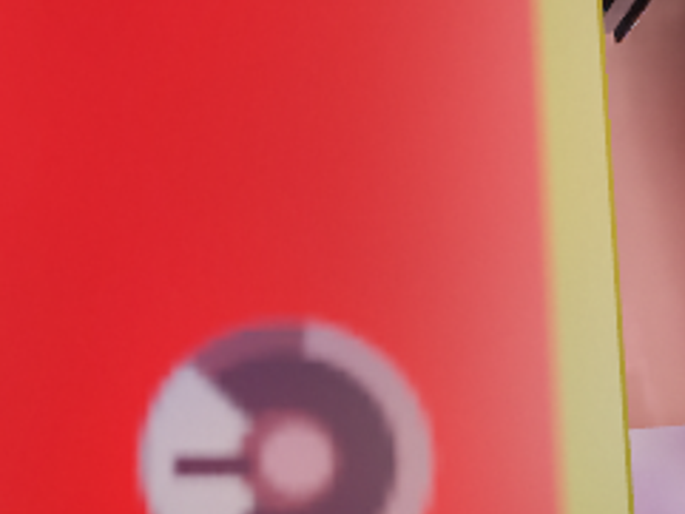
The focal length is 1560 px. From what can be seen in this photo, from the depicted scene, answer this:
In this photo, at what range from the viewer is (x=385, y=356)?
0.476 feet

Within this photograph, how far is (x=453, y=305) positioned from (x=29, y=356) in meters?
0.040

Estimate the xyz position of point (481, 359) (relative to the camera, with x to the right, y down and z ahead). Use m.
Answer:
(0.013, 0.009, 0.146)

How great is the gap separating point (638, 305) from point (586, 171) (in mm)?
261

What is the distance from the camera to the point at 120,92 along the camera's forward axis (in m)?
0.149

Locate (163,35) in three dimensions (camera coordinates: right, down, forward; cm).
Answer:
(-1.7, -2.2, 15.0)

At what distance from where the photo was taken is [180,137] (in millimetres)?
148

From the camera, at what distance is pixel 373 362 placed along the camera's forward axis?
145 mm

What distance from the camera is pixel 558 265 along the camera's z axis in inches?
5.84

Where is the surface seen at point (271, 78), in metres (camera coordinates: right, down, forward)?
(-0.007, -0.017, 0.150)

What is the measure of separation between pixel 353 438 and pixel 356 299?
13 mm

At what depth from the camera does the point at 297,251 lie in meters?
0.147

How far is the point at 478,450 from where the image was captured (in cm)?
14.4

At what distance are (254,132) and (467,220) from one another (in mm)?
22

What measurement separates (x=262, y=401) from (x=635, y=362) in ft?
0.883

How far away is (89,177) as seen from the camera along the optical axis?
0.147 meters

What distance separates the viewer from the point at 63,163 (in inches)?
5.77
